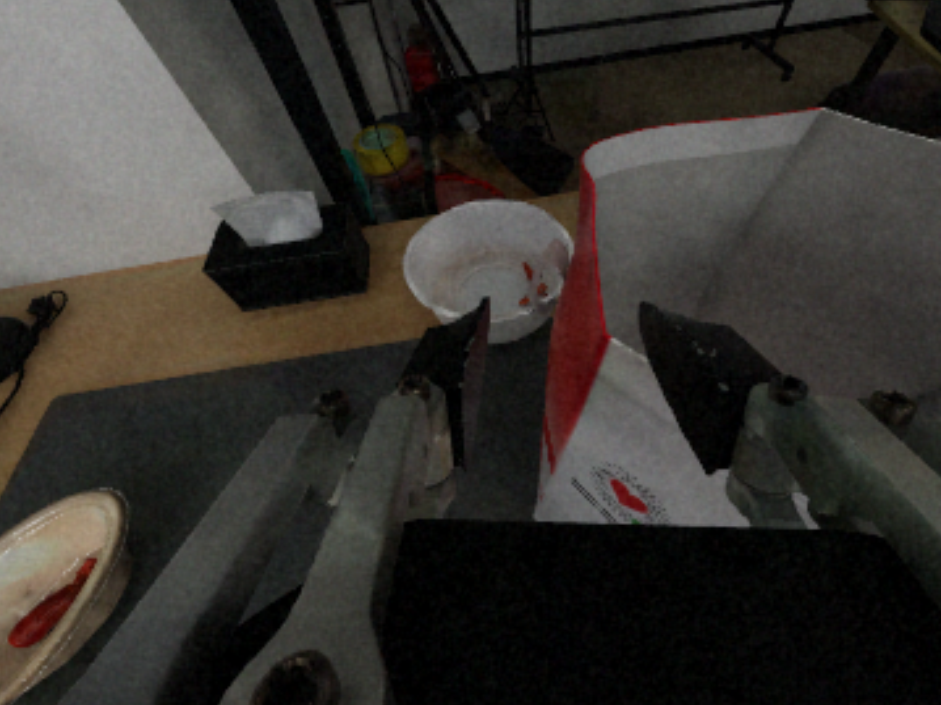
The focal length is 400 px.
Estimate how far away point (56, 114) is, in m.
0.519
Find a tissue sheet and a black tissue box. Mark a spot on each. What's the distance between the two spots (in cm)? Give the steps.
Tissue sheet: at (284, 224), depth ≈ 58.6 cm
Black tissue box: at (252, 271), depth ≈ 57.9 cm
Gap across the image ≈ 8.2 cm
Depth gap = 58.6 − 57.9 = 0.7 cm
Distance = √(gap across the image² + depth gap²) = √(8.2² + 0.7²) = 8.2 cm
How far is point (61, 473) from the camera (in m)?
0.511
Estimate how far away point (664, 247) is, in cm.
32.6
